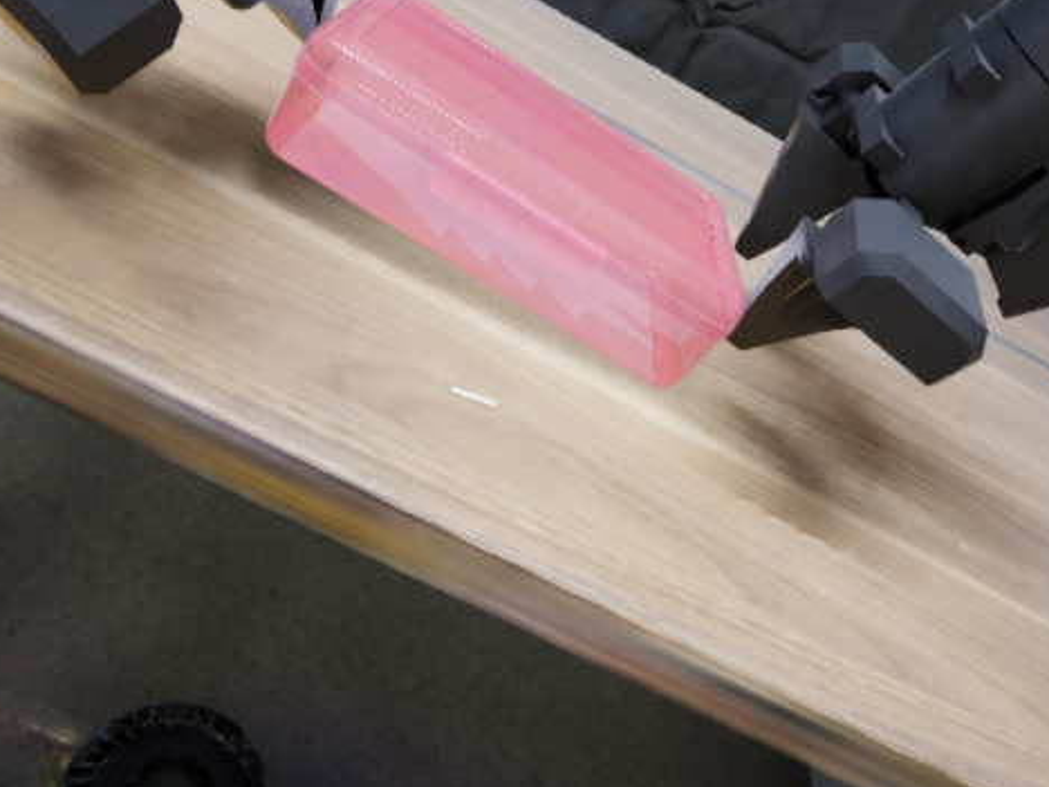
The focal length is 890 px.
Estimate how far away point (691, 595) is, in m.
0.291
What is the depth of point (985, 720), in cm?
31.4
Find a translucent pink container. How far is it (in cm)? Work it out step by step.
Location: (393, 93)
Endpoints: (301, 47), (741, 318)
Span in pixels = √((741 - 301)² + (318 - 47)²) = 517 px
Physical span ≈ 19.8 cm
Depth = focal length · physical span / span in pixels = 890 · 19.8 / 517 = 34.1 cm
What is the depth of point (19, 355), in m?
0.250
